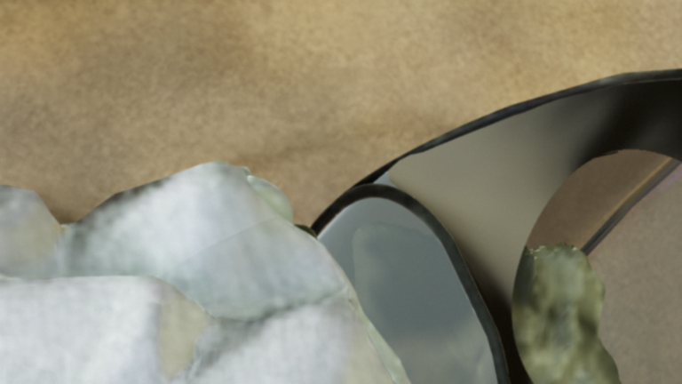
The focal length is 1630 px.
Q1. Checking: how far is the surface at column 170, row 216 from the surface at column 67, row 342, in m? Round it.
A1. A string stretched from the surface at column 170, row 216 to the surface at column 67, row 342 would measure 0.13 meters.

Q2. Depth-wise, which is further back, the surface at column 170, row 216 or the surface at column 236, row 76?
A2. Of the two, the surface at column 170, row 216 and the surface at column 236, row 76, the farther is the surface at column 236, row 76.

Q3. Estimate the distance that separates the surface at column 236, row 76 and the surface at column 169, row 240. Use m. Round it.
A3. From the surface at column 236, row 76 to the surface at column 169, row 240 it is 0.72 meters.

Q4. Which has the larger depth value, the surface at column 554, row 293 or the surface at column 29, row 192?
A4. Of the surface at column 554, row 293 and the surface at column 29, row 192, the camera is farther from the surface at column 554, row 293.

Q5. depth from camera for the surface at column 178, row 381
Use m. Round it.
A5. From where the picture was taken, the surface at column 178, row 381 is about 0.96 meters away.

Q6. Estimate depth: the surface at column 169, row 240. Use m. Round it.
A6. Relative to the camera, the surface at column 169, row 240 sits at a depth of 1.05 meters.

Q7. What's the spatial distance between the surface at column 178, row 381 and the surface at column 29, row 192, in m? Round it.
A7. The direct distance between the surface at column 178, row 381 and the surface at column 29, row 192 works out to 0.19 meters.

